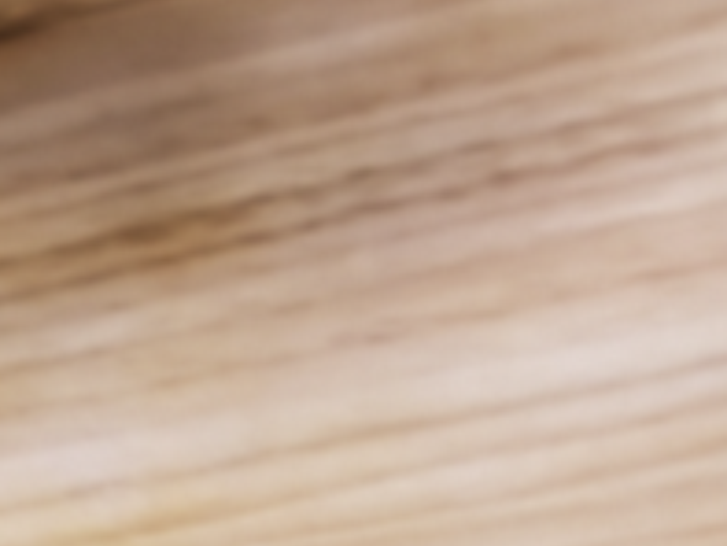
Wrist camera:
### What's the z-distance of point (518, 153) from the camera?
That's 8 in.

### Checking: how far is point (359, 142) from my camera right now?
8 in or so.

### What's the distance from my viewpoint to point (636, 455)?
Depth: 9 in.

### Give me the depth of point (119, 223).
Close to 8 in.

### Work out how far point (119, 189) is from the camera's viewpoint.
The depth is 8 in.

